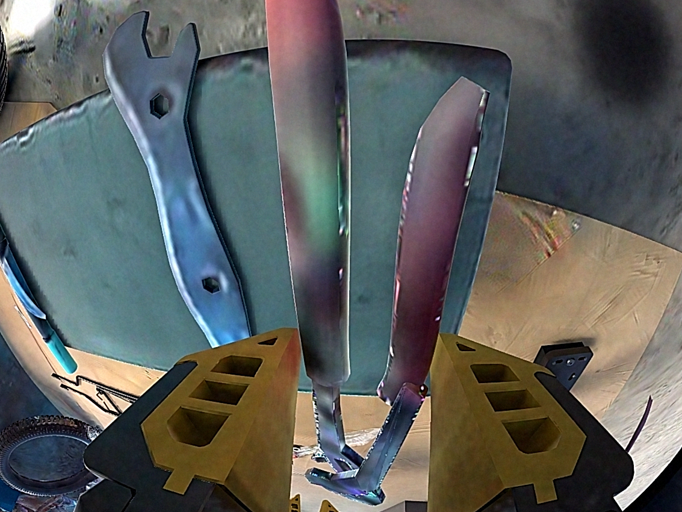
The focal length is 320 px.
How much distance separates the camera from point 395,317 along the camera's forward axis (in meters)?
0.083

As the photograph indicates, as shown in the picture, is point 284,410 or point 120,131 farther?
point 120,131

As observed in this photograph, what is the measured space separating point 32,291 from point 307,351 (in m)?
0.276

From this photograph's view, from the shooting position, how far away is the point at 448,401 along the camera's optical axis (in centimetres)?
7.0

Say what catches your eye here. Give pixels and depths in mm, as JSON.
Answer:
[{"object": "loose black tyre", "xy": [21, 427], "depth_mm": 445}, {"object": "dark blue rod", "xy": [0, 249], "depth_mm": 147}, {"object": "pliers", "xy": [421, 252], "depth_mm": 68}]

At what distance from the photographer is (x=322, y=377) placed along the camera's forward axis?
89 millimetres

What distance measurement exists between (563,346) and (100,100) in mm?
459

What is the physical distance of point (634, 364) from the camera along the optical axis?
32.9cm

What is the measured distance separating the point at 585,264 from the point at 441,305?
276 mm

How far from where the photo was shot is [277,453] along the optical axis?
0.211ft

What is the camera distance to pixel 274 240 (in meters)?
0.138

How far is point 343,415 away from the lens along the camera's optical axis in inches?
16.21

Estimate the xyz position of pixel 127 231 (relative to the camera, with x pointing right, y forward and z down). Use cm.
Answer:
(-11.2, 14.2, -1.4)

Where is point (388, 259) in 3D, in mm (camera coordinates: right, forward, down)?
(21, 139, 1)

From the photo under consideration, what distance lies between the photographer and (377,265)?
0.141 m

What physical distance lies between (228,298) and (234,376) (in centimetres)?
9.6

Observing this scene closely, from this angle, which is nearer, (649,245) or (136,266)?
(136,266)

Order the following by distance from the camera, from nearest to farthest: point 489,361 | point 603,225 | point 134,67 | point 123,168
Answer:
point 489,361 → point 134,67 → point 123,168 → point 603,225
